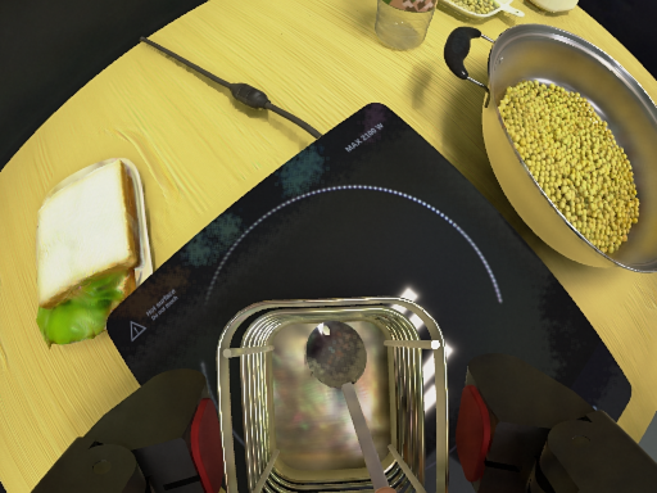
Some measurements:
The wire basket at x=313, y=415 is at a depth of 18 centimeters.
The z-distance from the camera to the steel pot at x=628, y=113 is 27 centimeters.
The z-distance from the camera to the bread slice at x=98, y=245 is 23 centimeters.
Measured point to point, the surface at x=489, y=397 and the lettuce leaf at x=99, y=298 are 27 centimeters apart.
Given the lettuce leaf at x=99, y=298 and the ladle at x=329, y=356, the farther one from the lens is the lettuce leaf.
